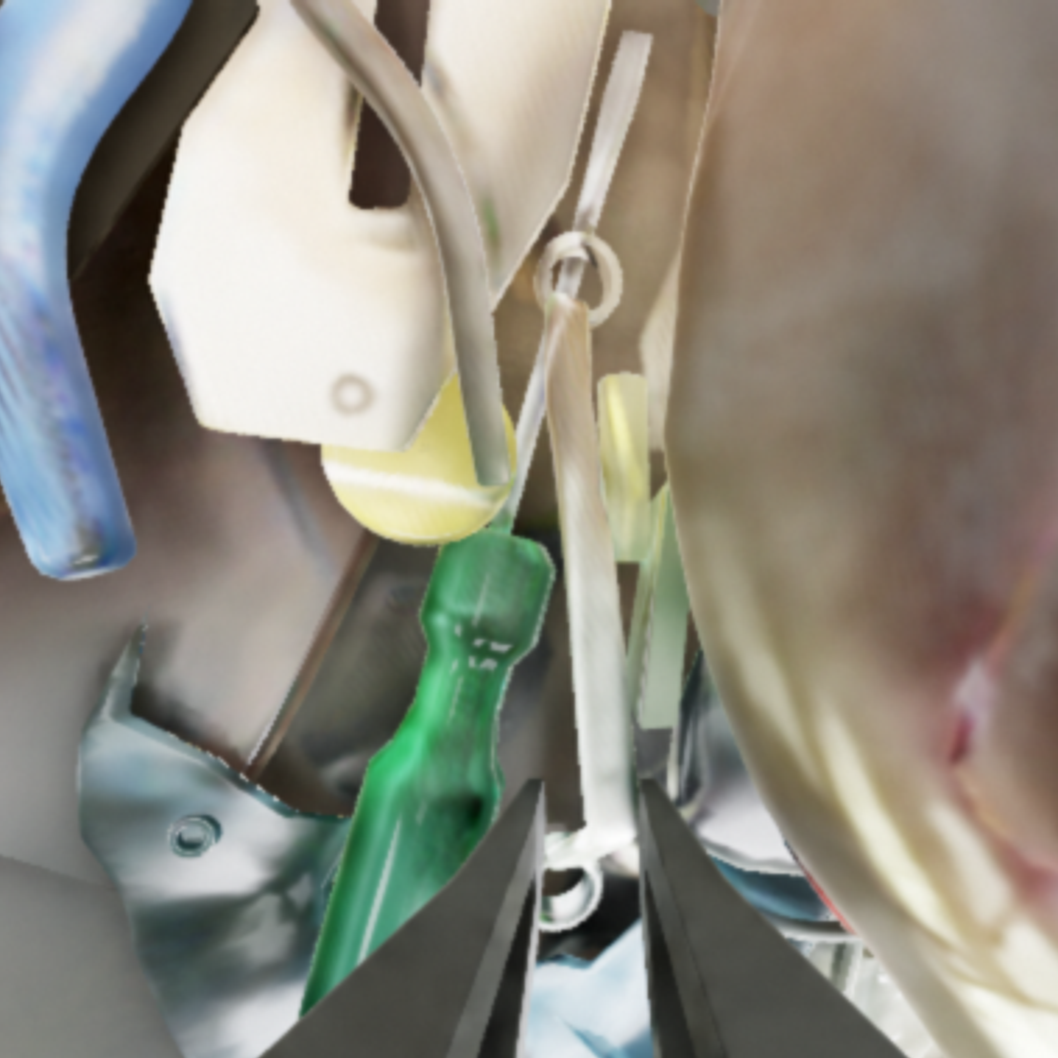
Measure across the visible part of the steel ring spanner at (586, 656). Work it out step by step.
Physical size ≈ 14.5 cm
Edge pixels: (583, 232), (589, 912)
Size in the image = √((589 - 583)² + (912 - 232)²) = 680 px
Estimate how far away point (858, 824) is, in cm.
6.6
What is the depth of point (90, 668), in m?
0.10
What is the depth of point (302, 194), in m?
0.09
